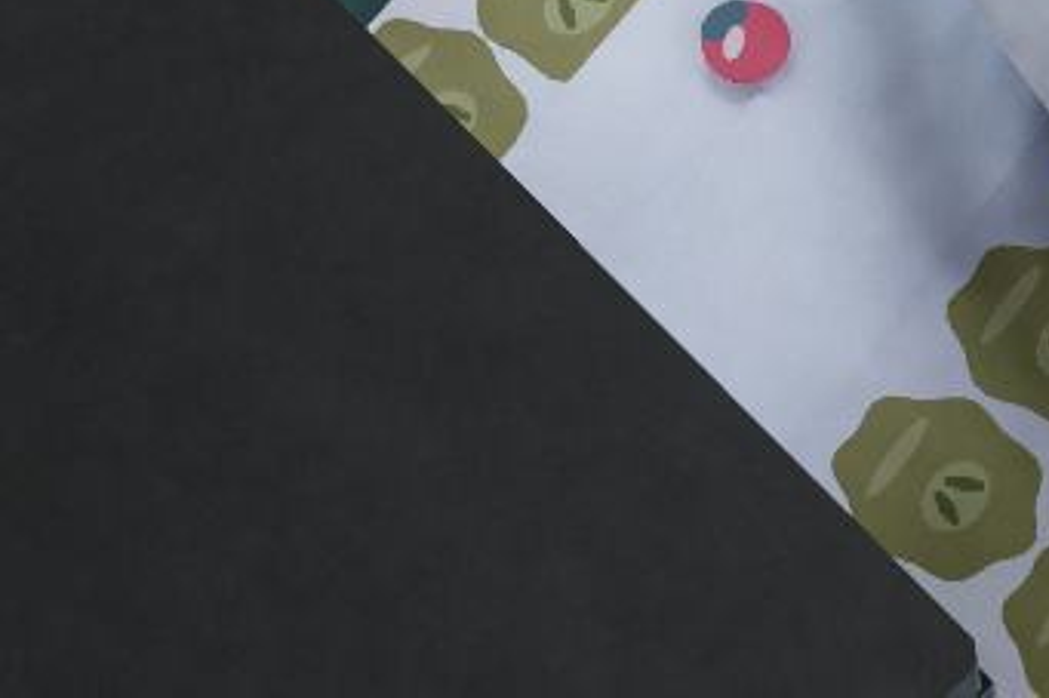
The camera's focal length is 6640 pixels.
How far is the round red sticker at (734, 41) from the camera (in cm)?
134.3
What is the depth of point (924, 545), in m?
1.28
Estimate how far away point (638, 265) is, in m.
1.31
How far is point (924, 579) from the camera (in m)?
1.28
